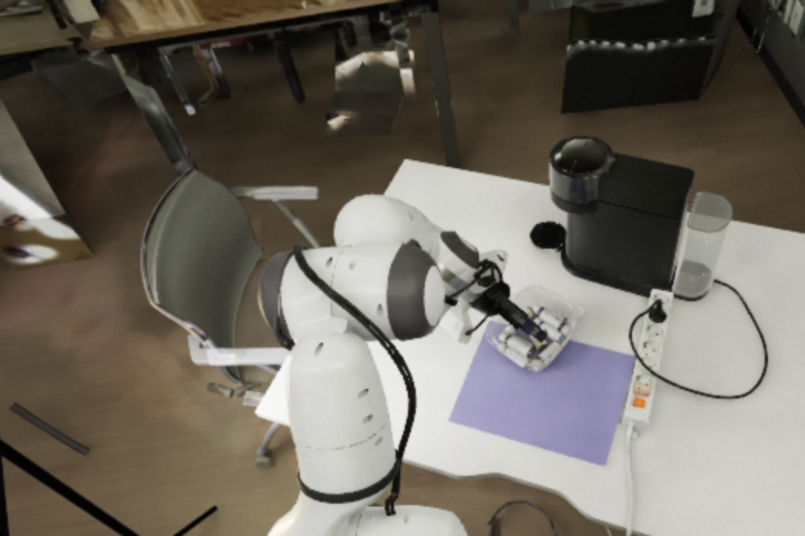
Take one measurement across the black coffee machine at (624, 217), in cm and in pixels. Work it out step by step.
Physical size ≈ 26.3 cm
Edge pixels: (555, 204), (682, 229)
Size in pixels = √((682 - 555)² + (229 - 204)²) = 129 px
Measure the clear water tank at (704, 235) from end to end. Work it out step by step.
Physical size ≈ 23.4 cm
Edge pixels: (687, 296), (716, 194)
Size in pixels = √((716 - 687)² + (296 - 194)²) = 106 px
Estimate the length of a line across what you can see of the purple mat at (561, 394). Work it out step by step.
Physical size ≈ 32.6 cm
Edge pixels: (469, 368), (620, 411)
Size in pixels = √((620 - 469)² + (411 - 368)²) = 157 px
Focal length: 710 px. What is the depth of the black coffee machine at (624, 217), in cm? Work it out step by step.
Depth = focal length · physical size / size in pixels = 710 · 26.3 / 129 = 144.8 cm
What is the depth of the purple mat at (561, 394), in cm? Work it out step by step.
Depth = focal length · physical size / size in pixels = 710 · 32.6 / 157 = 147.4 cm
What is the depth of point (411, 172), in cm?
188.8
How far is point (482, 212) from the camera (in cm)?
177.8
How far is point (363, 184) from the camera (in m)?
2.949
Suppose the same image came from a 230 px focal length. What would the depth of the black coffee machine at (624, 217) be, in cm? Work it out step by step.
Depth = focal length · physical size / size in pixels = 230 · 26.3 / 129 = 46.9 cm
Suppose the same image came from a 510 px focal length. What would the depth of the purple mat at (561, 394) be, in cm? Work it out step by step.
Depth = focal length · physical size / size in pixels = 510 · 32.6 / 157 = 105.9 cm
